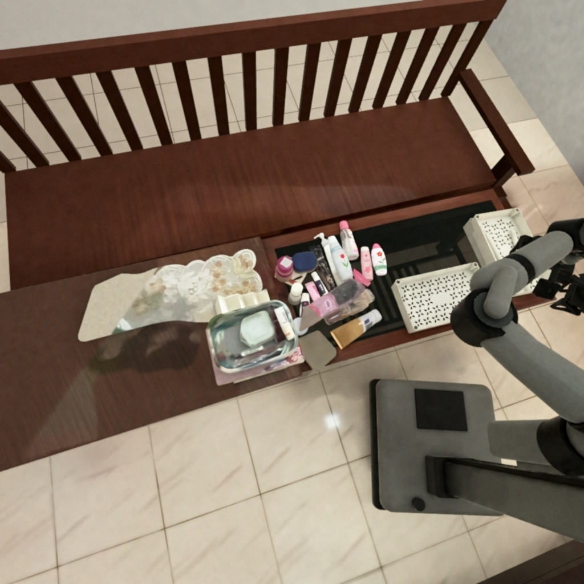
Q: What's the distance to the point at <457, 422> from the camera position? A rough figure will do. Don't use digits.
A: One hundred thirty-nine centimetres.
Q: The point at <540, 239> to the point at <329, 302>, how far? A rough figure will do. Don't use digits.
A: Sixty-two centimetres.
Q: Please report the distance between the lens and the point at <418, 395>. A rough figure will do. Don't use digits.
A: One hundred forty-one centimetres.
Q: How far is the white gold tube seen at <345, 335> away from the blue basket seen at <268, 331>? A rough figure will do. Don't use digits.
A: Thirty-nine centimetres.
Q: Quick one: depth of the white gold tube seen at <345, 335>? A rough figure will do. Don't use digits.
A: One hundred twenty-two centimetres.
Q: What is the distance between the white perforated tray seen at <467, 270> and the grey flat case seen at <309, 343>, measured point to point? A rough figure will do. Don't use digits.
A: Sixty-six centimetres.
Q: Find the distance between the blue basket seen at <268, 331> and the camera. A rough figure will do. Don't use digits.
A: Ninety-one centimetres.
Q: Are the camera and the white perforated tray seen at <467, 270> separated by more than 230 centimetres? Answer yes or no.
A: No.
